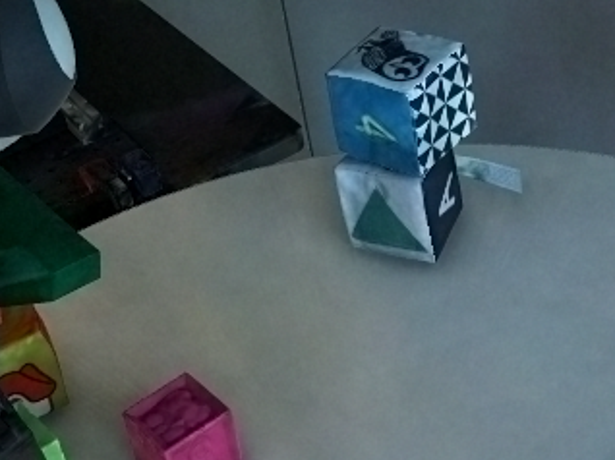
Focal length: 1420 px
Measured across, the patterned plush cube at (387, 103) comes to 12 cm.
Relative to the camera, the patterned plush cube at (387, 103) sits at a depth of 105 cm.
